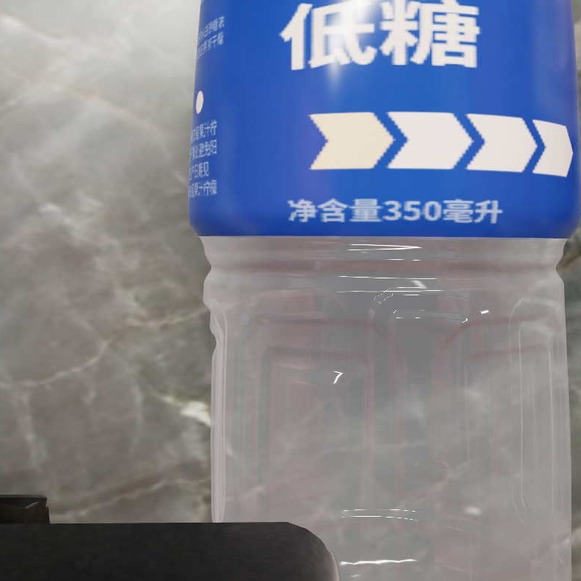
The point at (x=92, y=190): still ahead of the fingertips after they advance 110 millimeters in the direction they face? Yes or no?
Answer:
no
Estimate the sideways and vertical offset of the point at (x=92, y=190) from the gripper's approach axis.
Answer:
5.2 centimeters to the left; 5.9 centimeters up
